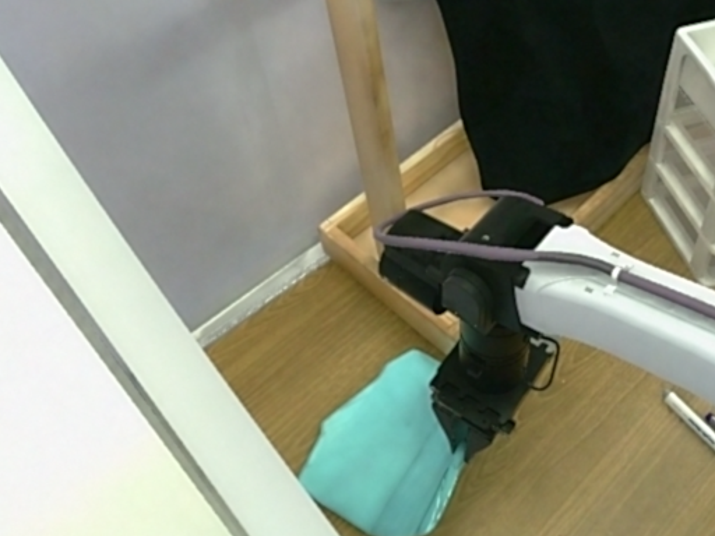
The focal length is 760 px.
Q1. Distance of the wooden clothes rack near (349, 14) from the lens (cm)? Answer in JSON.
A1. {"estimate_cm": 60.5}

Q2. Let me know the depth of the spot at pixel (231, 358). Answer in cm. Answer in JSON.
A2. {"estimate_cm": 92.1}

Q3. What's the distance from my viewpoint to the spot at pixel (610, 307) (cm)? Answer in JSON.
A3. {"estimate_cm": 44.5}

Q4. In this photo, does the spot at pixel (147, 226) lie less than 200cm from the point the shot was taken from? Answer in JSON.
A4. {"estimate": true}

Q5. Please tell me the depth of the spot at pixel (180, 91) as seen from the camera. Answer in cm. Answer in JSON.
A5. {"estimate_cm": 73.5}

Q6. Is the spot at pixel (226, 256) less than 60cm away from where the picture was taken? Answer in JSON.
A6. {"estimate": false}

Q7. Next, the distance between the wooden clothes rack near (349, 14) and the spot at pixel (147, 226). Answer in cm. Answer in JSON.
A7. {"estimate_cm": 33.6}

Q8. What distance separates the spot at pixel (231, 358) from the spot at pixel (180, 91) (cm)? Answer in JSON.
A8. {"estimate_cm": 32.8}

